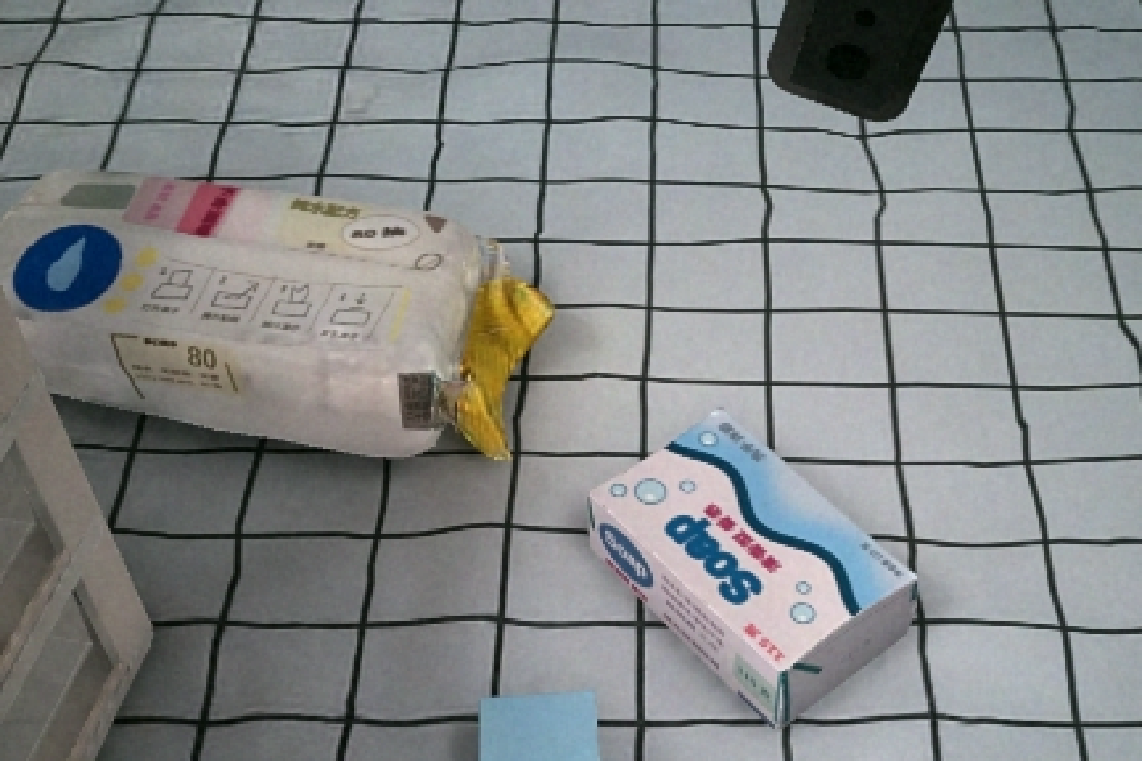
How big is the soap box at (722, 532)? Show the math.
Real span ≈ 10.1 cm
Opposite edges: (647, 457), (859, 668)
Apparent span = √((859 - 647)² + (668 - 457)²) = 299 px
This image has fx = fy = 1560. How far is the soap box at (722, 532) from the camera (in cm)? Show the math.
Depth = focal length · real span / apparent span = 1560 · 10.1 / 299 = 52.7 cm
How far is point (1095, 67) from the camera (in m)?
0.728
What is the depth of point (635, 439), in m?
0.587
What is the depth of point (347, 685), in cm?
52.0
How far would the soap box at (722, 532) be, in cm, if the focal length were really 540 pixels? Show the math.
Depth = focal length · real span / apparent span = 540 · 10.1 / 299 = 18.2 cm
